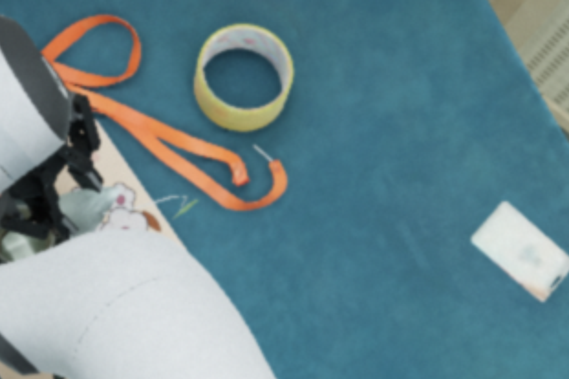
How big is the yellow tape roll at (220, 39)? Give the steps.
True size ≈ 10.1 cm
Edges: (226, 127), (259, 27)
Apparent size = √((259 - 226)² + (127 - 27)²) = 105 px
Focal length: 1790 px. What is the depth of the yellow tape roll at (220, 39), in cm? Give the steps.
Depth = focal length · true size / apparent size = 1790 · 10.1 / 105 = 172.2 cm
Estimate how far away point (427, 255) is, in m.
1.75
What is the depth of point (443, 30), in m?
1.81
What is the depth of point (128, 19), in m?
1.74
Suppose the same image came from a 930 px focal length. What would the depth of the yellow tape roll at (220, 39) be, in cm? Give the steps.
Depth = focal length · true size / apparent size = 930 · 10.1 / 105 = 89.5 cm
